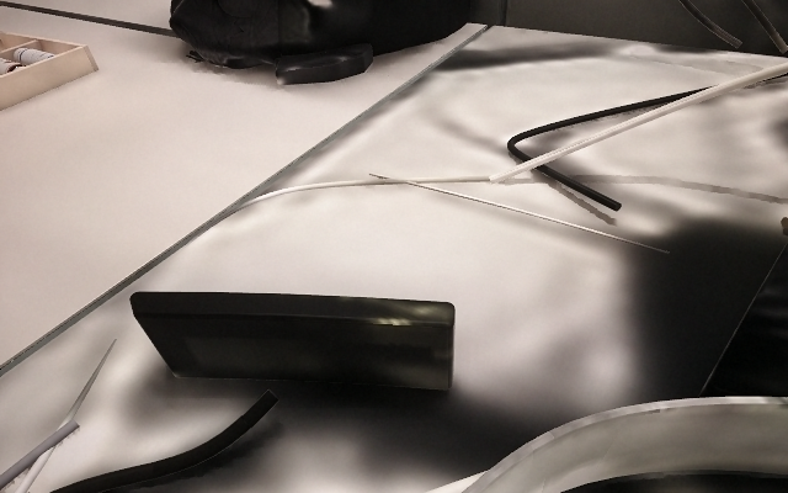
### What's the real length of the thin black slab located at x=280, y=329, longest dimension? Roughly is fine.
0.12 metres.

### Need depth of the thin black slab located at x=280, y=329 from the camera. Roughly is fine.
0.18 metres.

